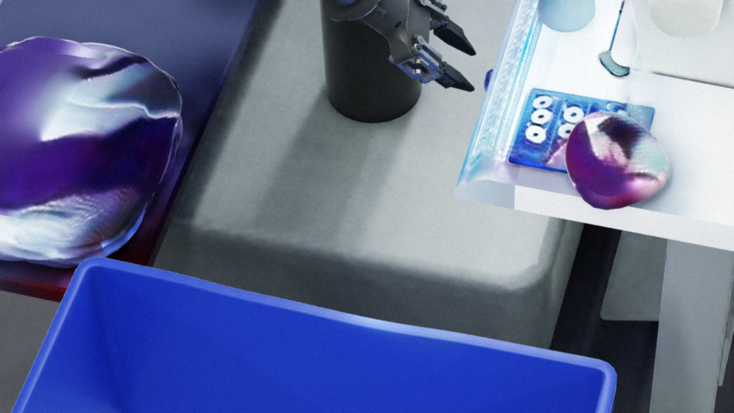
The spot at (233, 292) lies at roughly 2.37 m from the camera.
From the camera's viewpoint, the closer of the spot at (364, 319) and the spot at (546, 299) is the spot at (364, 319).
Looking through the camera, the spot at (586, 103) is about 2.37 m away.
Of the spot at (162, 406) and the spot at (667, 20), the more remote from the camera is the spot at (162, 406).
